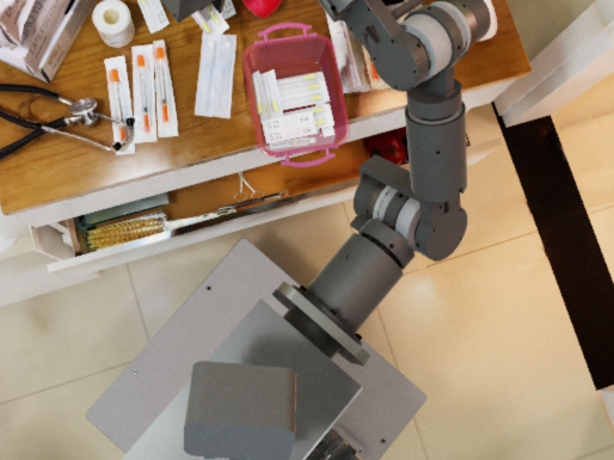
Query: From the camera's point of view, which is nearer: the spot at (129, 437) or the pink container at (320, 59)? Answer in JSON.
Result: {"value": "pink container at (320, 59)"}
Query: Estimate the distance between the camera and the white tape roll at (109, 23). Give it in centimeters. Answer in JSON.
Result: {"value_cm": 115.9}
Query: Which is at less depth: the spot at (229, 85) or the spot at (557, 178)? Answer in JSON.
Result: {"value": "spot at (229, 85)"}
